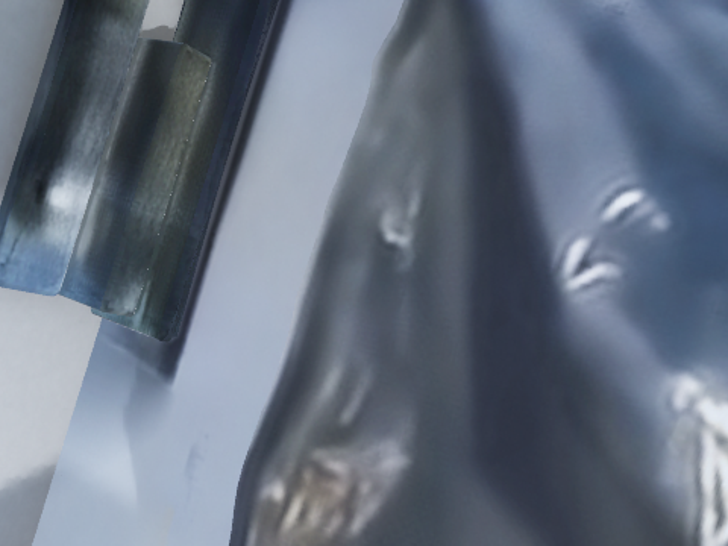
Depth estimate for the dark elongated slab at (28, 234), please. 31.7 centimetres
How far into the scene is the surface at (232, 140), counting from the camera? 34.0 centimetres
Tell me how far into the scene the surface at (141, 137) sits, measured from the camera. 33.2 centimetres
How far away does the surface at (35, 240) sit from the point where this was shot? 32.0 centimetres
